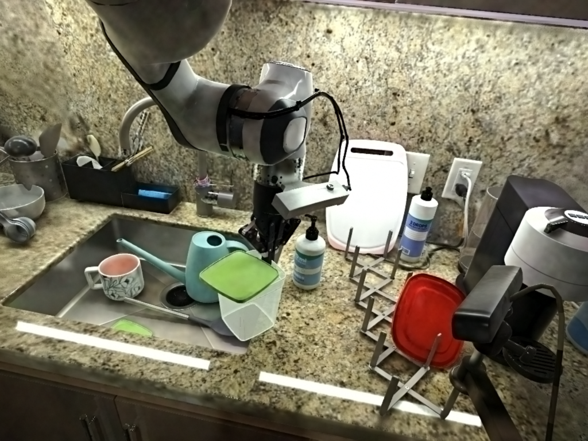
**Can you tell how far the mug at pixel (115, 283) is from the camera, in cm? Use a full sentence.**
In camera coordinates, the mug at pixel (115, 283) has a depth of 93cm.

**Which sits further from the lens, the gray measuring cups at pixel (18, 229) or the black sink caddy at pixel (101, 191)? Use a full sentence.**
Between the black sink caddy at pixel (101, 191) and the gray measuring cups at pixel (18, 229), the object deeper in the scene is the black sink caddy.

**What's the length of the vector from the mug at pixel (115, 283) to the spot at (491, 216), in cm? Use a full sentence.**
The Euclidean distance from the mug at pixel (115, 283) to the spot at (491, 216) measures 92cm.

**Using depth, how far is the kitchen utensil at pixel (53, 136) from the gray measuring cups at pixel (18, 229), in cm? Use a full sentence.**
The kitchen utensil at pixel (53, 136) and the gray measuring cups at pixel (18, 229) are 28cm apart.

**Tell me the distance between the green lid at pixel (230, 281) and the spot at (430, 305). Use cm. Use a full sentence.**
The distance of the green lid at pixel (230, 281) from the spot at (430, 305) is about 38cm.

**what depth is the spot at (491, 216) at
Use cm. Use a full sentence.**
The depth at the spot at (491, 216) is 79cm.

**The kitchen utensil at pixel (53, 136) vs the spot at (497, 6), which is nearer the lens? Use a full sentence.**
Out of the kitchen utensil at pixel (53, 136) and the spot at (497, 6), closest to the camera is the spot at (497, 6).

